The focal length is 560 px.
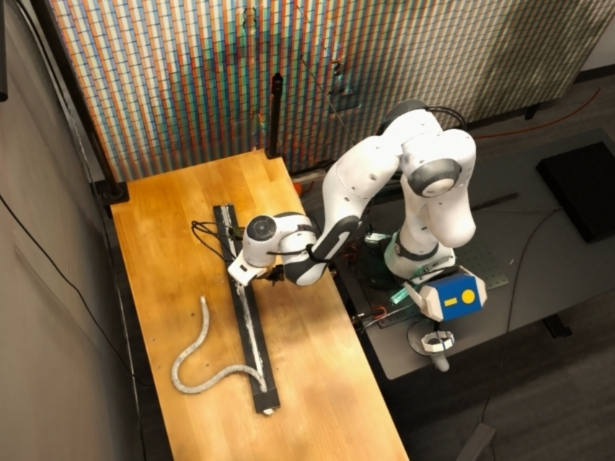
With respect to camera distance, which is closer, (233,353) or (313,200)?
(233,353)

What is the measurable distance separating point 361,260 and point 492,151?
1554 mm

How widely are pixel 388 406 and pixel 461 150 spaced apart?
144.7cm

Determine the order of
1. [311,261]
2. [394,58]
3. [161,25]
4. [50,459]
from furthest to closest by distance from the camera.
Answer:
[394,58]
[161,25]
[311,261]
[50,459]

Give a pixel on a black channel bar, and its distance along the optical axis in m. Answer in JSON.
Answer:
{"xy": [254, 343], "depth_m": 1.659}

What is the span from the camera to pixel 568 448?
2.33 m

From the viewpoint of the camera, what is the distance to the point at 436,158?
44.34 inches

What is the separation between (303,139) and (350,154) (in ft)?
4.37

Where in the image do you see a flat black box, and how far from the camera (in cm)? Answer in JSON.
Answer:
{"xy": [599, 184], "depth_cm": 197.3}

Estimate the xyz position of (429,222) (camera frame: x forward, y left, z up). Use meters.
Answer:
(1.443, -0.311, 0.021)

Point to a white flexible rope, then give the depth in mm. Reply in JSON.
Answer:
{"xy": [252, 372], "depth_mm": 1587}

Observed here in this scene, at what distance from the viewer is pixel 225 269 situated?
1768 millimetres

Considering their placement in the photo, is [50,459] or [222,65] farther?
[222,65]

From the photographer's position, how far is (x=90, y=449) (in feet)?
4.46

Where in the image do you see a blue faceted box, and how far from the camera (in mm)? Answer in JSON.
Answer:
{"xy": [448, 303], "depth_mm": 1545}

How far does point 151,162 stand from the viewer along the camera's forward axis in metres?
2.22

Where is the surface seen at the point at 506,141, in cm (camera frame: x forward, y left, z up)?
(306.5, -107.6, 48.1)

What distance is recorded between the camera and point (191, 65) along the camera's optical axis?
6.255 feet

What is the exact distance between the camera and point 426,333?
5.610ft

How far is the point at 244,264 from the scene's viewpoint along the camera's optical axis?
1.43 metres

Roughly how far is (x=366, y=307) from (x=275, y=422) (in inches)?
17.27
